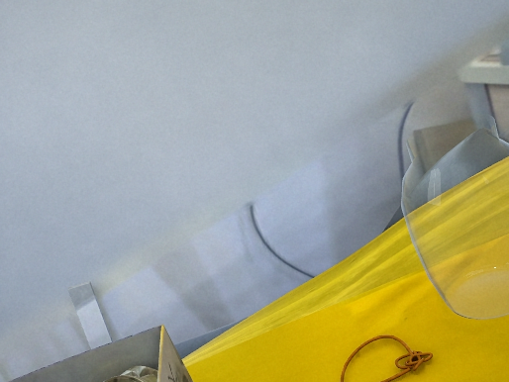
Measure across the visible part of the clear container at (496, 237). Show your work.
Physical span ≈ 18.9 cm
Edge pixels: (448, 116), (498, 317)
Apparent span = √((498 - 448)² + (317 - 116)²) = 207 px
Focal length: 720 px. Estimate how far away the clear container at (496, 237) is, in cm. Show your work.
Depth = focal length × physical span / apparent span = 720 × 18.9 / 207 = 65.7 cm
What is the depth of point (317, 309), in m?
0.867
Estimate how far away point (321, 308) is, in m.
0.863
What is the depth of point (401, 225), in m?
1.006
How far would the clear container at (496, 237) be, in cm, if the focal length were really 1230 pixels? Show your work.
Depth = focal length × physical span / apparent span = 1230 × 18.9 / 207 = 112.3 cm
